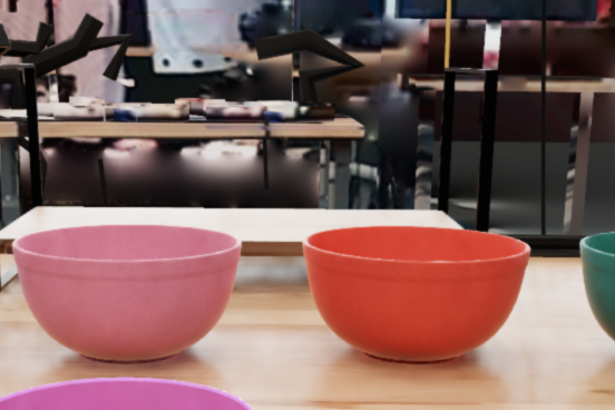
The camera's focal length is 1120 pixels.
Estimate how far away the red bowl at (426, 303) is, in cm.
69.8
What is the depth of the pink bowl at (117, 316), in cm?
69.5
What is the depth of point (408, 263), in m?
0.661
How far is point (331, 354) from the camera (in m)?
0.739
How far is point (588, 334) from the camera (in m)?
0.801
